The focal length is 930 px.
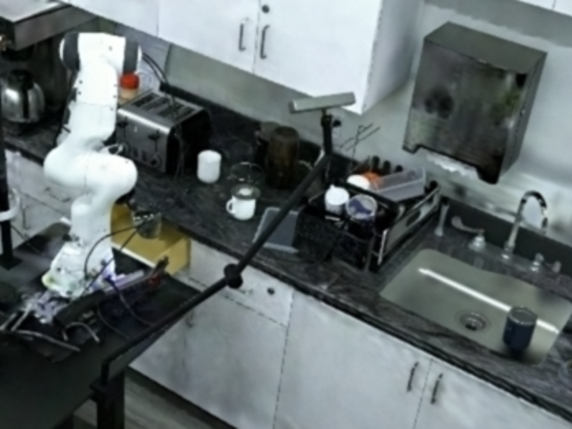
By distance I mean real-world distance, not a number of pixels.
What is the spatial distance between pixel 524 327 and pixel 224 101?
1.41 m

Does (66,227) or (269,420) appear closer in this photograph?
(66,227)

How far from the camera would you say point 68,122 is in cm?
275.3

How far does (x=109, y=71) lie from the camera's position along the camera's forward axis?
2.46 m

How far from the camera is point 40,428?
229.8 cm

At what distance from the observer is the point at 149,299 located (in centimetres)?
274.8

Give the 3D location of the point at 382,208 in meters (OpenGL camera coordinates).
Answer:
(0.310, 0.020, -2.969)

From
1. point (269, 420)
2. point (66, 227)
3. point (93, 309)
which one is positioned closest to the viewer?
point (93, 309)

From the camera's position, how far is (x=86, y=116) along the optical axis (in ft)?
8.07

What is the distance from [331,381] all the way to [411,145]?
796 millimetres

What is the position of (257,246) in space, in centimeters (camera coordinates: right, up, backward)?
(-7.2, -8.0, -230.3)

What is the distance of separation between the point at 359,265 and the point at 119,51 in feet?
3.18

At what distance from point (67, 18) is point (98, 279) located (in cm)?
116.0

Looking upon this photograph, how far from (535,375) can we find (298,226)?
32.84 inches

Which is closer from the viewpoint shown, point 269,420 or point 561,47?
point 561,47

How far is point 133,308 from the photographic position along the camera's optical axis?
269.7 cm

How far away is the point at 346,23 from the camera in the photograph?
8.890 ft

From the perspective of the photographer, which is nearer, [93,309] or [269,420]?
[93,309]

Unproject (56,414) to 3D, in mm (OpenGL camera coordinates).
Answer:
(-582, -507, -2341)

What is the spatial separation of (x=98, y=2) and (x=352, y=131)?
39.28 inches

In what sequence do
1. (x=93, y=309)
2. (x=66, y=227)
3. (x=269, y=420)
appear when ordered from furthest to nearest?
(x=269, y=420)
(x=66, y=227)
(x=93, y=309)

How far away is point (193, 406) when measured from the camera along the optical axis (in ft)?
11.66

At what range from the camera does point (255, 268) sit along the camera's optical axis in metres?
2.93
